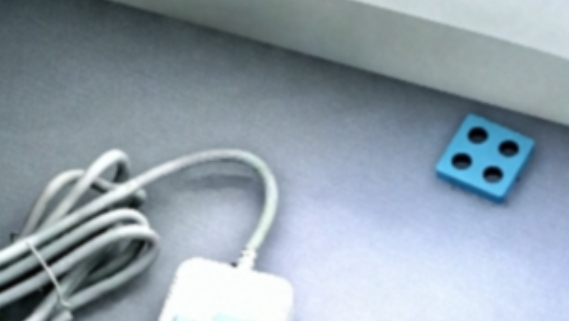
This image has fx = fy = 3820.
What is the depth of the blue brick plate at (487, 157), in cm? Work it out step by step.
True size ≈ 4.6 cm
Opposite edges: (449, 143), (520, 174)
Size in the image = √((520 - 449)² + (174 - 143)²) = 77 px
Depth = focal length × true size / size in the image = 3820 × 4.6 / 77 = 228.2 cm
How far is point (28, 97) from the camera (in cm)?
231.9
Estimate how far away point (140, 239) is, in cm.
223.4
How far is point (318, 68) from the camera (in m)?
2.32
